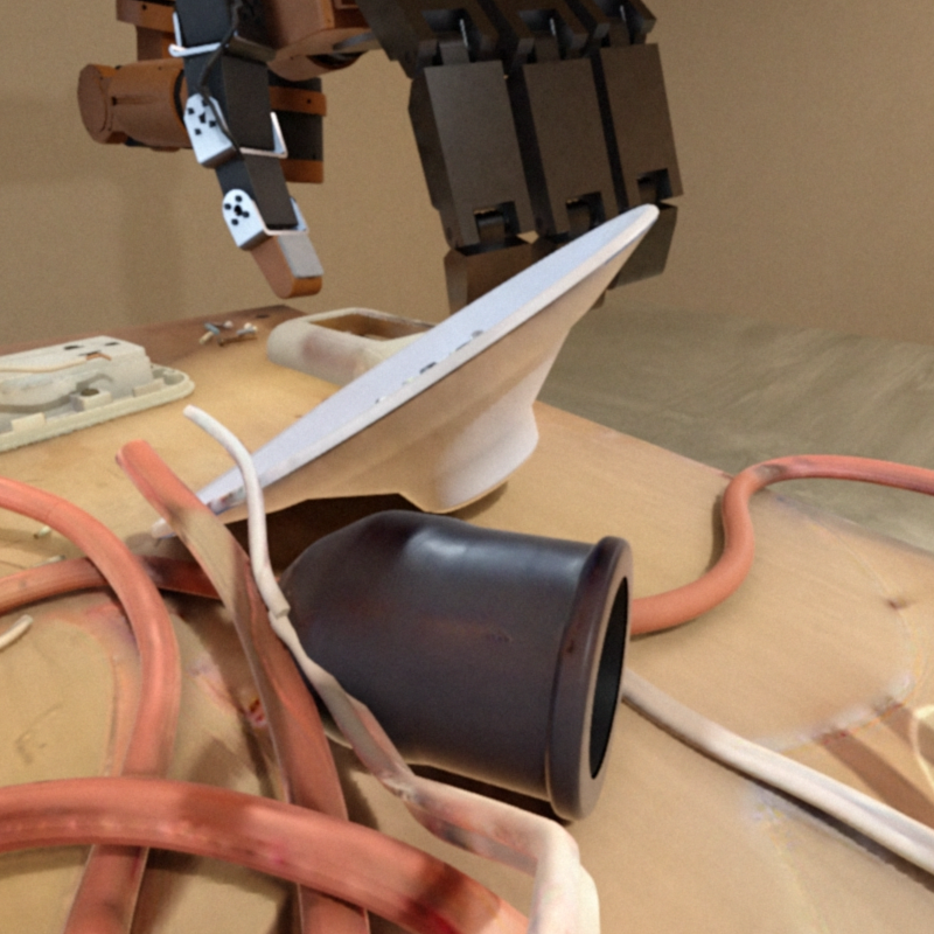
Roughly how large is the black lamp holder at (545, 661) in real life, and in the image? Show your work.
Actual span ≈ 5.5 cm
Opposite edges: (299, 643), (623, 682)
Span in the image = √((623 − 299)² + (682 − 643)²) = 326 px
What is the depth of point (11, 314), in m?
1.898
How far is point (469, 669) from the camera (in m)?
0.097
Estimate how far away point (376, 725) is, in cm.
10.0
